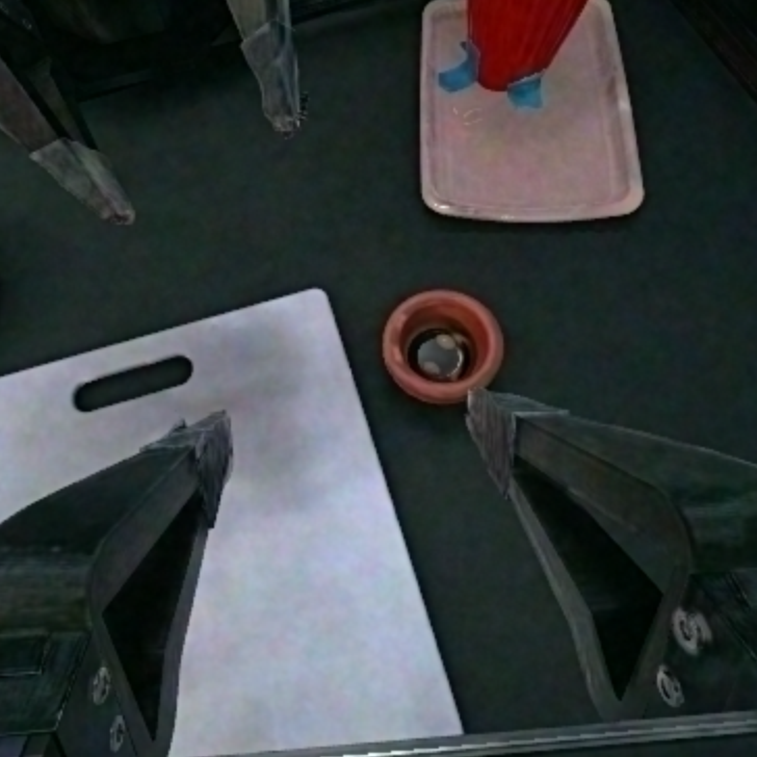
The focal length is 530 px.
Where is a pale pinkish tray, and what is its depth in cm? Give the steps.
Pixel: (500, 111)
Opposite edges: (422, 44), (617, 38)
Span in the image = √((617 - 422)² + (44 - 38)²) = 195 px
Physical span ≈ 14.8 cm
Distance = focal length · physical span / span in the image = 530 · 14.8 / 195 = 40.2 cm
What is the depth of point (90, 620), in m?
0.071
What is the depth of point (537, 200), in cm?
37.5
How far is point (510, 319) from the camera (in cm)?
34.8
